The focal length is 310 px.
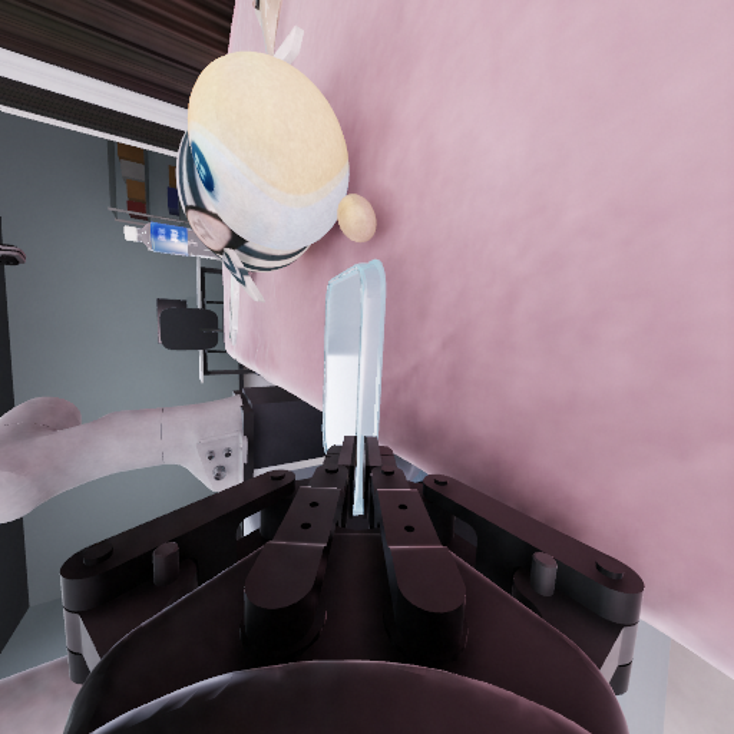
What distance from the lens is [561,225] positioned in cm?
9.3

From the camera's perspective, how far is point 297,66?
0.303 metres

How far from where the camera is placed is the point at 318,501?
83 mm

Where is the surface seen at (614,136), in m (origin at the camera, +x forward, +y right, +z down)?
(0.081, 0.065, -0.061)

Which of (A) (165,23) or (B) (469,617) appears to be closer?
(B) (469,617)

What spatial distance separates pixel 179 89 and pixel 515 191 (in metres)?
1.493

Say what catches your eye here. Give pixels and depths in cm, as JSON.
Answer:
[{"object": "yellow plush toy", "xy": [255, 132], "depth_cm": 15.4}]

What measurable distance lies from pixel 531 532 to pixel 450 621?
44mm

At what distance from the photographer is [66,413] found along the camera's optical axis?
1.844 feet

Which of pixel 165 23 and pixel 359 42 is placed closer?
pixel 359 42

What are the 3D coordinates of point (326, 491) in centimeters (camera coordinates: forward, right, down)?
(8.8, -1.2, 3.6)

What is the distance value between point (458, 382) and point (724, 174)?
0.087m

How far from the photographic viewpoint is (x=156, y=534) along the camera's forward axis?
0.246ft

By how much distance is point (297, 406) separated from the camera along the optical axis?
25.78 inches

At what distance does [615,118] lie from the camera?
3.17 inches

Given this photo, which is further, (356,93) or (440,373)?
(356,93)

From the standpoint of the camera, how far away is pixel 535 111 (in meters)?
0.099

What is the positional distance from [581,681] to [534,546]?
1.17 inches
